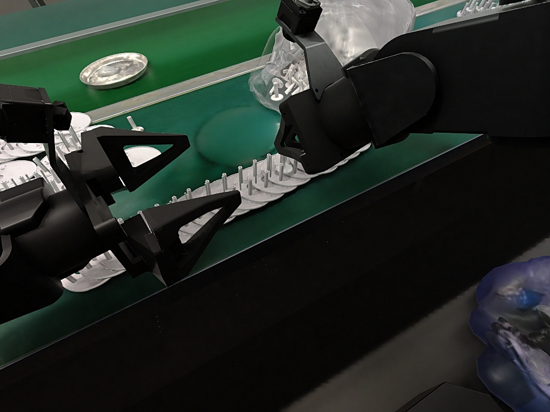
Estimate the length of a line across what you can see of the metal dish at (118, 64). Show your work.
Actual span ~ 13.1 cm
Edge pixels: (80, 79), (147, 62)
Span in pixels = sqrt((147 - 80)**2 + (79 - 62)**2) = 69 px
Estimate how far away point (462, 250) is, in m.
1.100
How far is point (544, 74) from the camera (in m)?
0.131
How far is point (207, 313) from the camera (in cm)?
102.7
